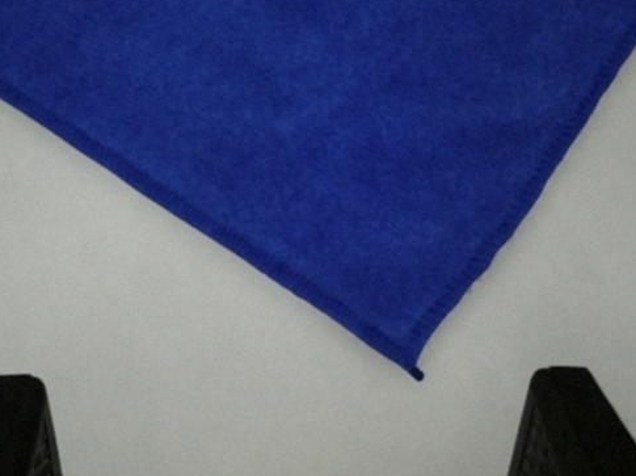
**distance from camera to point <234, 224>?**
The depth of point <234, 224> is 0.323 m.

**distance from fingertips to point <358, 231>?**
The straight-line distance between the gripper tips and point <358, 231> is 0.222 m.

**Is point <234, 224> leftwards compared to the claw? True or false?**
True

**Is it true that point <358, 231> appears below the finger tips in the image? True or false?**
False.

